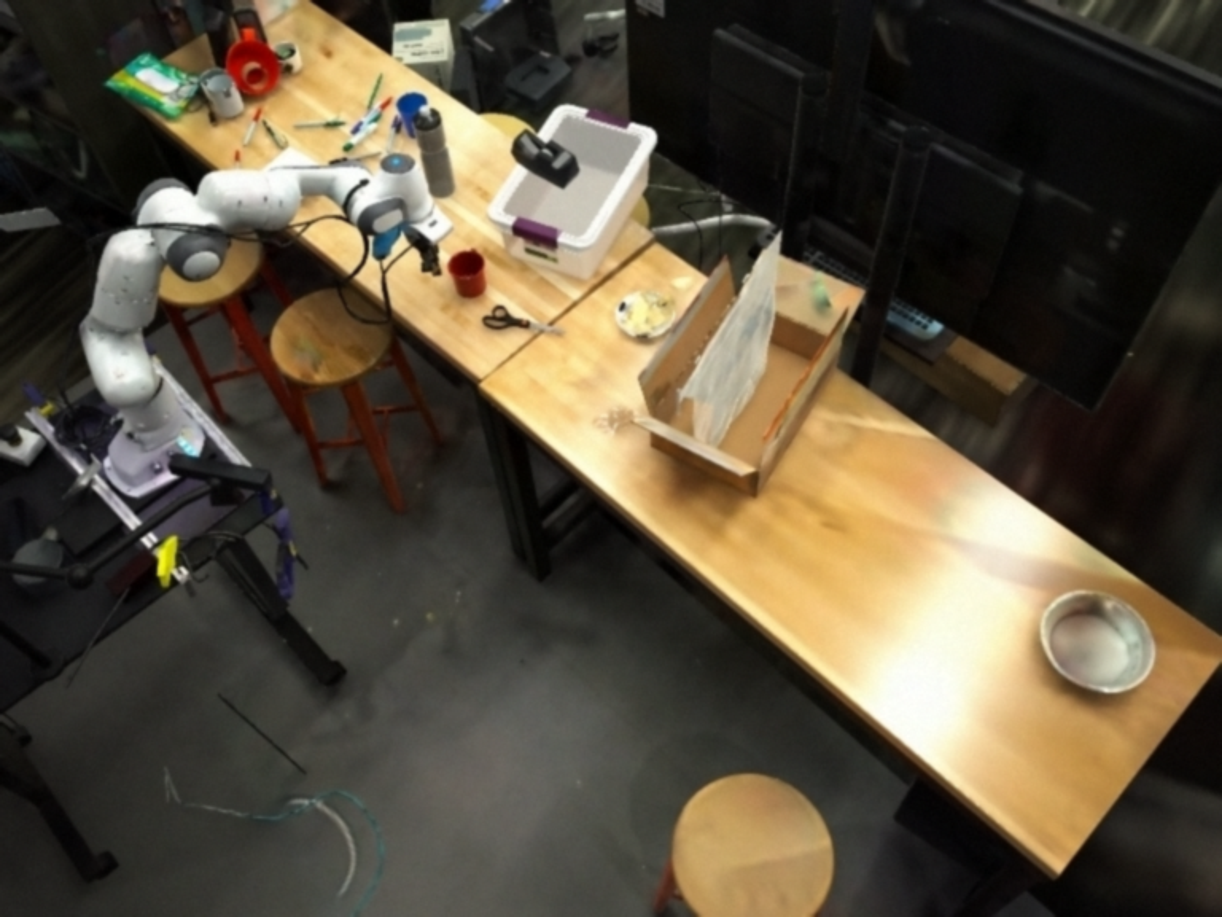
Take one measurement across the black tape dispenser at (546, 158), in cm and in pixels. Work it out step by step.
Physical size ≈ 16.8 cm
Opposite edges: (514, 141), (577, 175)
Size in the image = √((577 − 514)² + (175 − 141)²) = 72 px
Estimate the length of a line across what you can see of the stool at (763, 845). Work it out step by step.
Physical size ≈ 32.7 cm
Opposite edges: (671, 845), (832, 845)
Size in the image = 832 − 671 = 161 px
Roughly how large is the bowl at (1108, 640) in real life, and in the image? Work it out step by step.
Physical size ≈ 21.0 cm
Opposite edges: (1040, 641), (1153, 641)
Size in the image = 1153 − 1040 = 113 px
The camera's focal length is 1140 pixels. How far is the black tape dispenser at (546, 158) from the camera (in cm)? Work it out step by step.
Distance = focal length × physical size ÷ size in the image = 1140 × 16.8 ÷ 72 = 266.0 cm
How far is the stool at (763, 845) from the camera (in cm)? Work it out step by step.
Distance = focal length × physical size ÷ size in the image = 1140 × 32.7 ÷ 161 = 231.5 cm
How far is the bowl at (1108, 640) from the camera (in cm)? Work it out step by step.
Distance = focal length × physical size ÷ size in the image = 1140 × 21.0 ÷ 113 = 211.9 cm
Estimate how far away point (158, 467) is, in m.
2.467
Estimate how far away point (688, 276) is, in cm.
273.3
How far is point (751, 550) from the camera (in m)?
2.340
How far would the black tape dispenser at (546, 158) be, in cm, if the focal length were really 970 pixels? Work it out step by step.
Distance = focal length × physical size ÷ size in the image = 970 × 16.8 ÷ 72 = 226.3 cm
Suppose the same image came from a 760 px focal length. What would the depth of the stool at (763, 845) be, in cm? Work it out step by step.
Distance = focal length × physical size ÷ size in the image = 760 × 32.7 ÷ 161 = 154.4 cm
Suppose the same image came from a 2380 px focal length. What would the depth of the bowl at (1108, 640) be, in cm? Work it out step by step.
Distance = focal length × physical size ÷ size in the image = 2380 × 21.0 ÷ 113 = 442.3 cm
